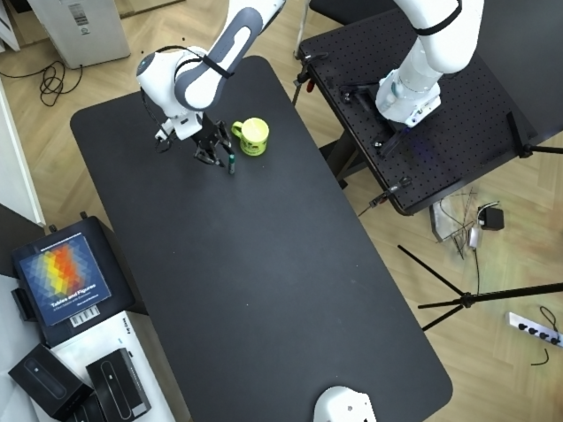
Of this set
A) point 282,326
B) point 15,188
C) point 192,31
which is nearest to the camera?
point 282,326

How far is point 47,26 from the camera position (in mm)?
1781

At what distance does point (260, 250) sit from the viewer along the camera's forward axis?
1154 mm

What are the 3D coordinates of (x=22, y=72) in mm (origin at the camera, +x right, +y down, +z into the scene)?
(-1370, -736, 2032)

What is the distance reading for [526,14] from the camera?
149.5 cm

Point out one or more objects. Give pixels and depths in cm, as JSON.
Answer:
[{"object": "black box", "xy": [55, 388], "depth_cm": 103.6}, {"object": "yellow green mug", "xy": [258, 144], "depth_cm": 117.5}, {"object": "blue book", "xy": [80, 279], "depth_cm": 127.5}]

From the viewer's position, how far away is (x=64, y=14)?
1.758 meters

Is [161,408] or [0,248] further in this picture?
[0,248]

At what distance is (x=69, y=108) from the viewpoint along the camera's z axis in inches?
79.00

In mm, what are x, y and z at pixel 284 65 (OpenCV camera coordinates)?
(19, -879, 2281)

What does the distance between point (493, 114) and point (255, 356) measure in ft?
3.710

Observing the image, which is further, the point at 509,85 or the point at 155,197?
the point at 509,85

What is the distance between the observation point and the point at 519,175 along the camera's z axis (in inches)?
89.76

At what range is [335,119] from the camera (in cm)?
221.6

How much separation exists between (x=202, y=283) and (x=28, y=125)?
1499mm

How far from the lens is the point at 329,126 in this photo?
2197 millimetres

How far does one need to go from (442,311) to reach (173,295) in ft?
4.813

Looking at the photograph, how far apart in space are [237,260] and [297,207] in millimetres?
256
